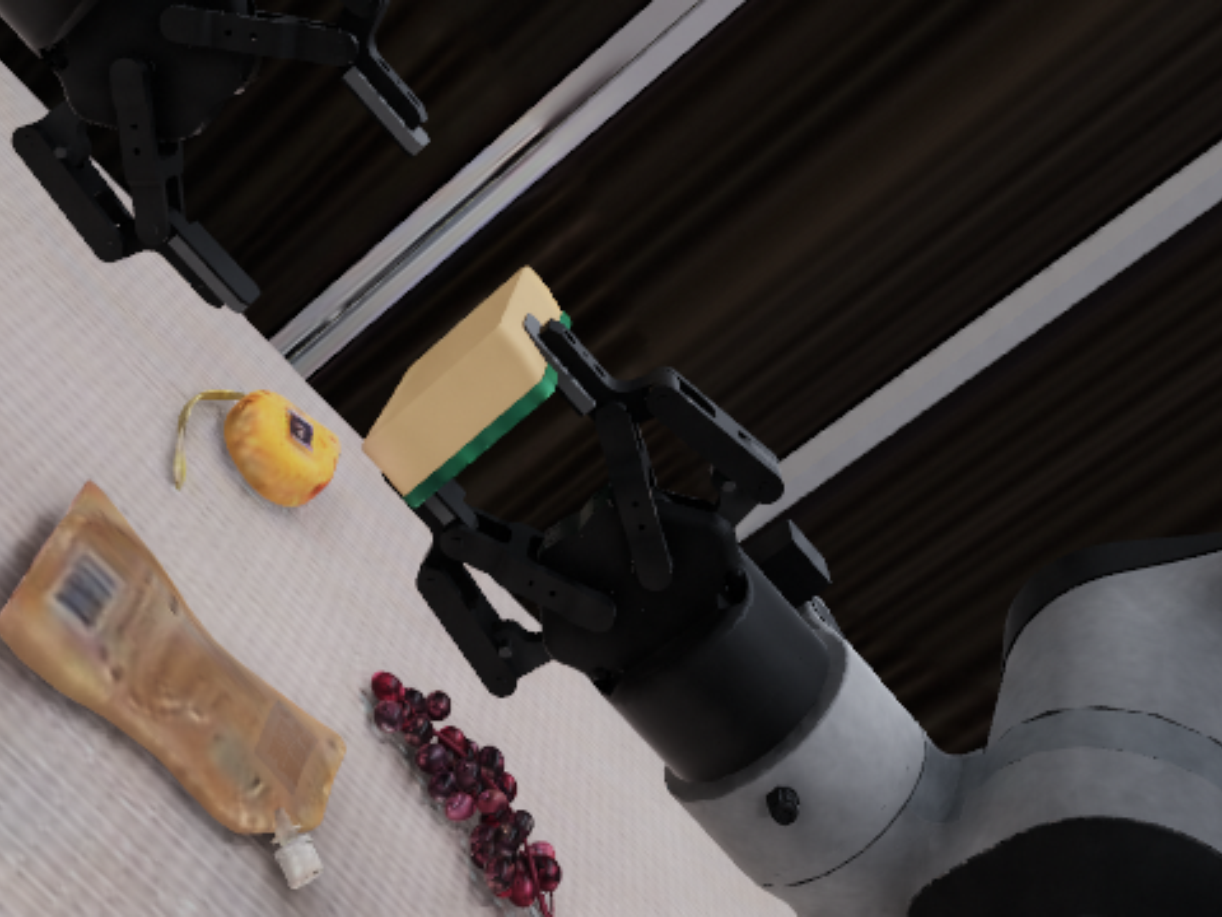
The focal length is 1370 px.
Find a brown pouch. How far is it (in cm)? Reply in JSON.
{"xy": [87, 615], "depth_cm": 57.2}
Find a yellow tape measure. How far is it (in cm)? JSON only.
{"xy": [309, 454], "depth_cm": 83.4}
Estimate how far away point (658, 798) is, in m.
1.028
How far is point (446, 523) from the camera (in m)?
0.495
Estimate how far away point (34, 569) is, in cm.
56.5
